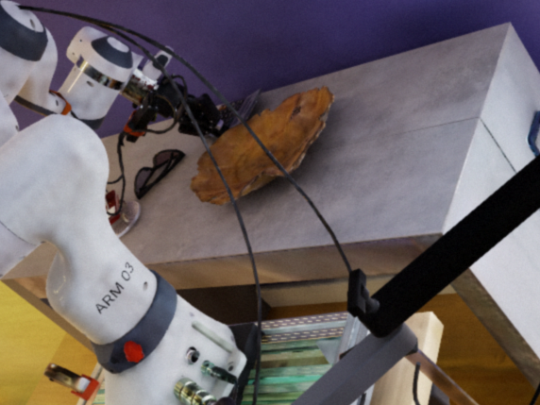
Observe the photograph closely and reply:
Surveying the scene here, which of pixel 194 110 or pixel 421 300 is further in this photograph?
pixel 194 110

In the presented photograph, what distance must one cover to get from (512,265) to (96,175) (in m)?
0.68

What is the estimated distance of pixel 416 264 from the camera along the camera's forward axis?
0.58m

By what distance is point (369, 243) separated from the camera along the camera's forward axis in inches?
47.72

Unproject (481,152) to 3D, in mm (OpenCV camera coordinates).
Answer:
(318, -75, 1237)

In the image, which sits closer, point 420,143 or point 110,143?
point 420,143

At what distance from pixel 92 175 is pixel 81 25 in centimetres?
101.5

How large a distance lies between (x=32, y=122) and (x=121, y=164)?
62.6 cm

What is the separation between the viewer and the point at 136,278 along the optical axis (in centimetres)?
97.8

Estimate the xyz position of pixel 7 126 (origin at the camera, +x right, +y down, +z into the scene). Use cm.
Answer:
(-31.4, -9.1, 98.3)

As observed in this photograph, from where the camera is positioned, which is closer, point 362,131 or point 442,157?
point 442,157

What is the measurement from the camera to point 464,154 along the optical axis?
1207 mm

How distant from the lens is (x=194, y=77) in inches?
71.66

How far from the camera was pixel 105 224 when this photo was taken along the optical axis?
94.4 centimetres

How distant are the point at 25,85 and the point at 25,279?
26.34 inches

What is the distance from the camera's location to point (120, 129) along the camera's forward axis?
6.824 feet

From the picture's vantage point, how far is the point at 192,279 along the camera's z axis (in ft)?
5.06
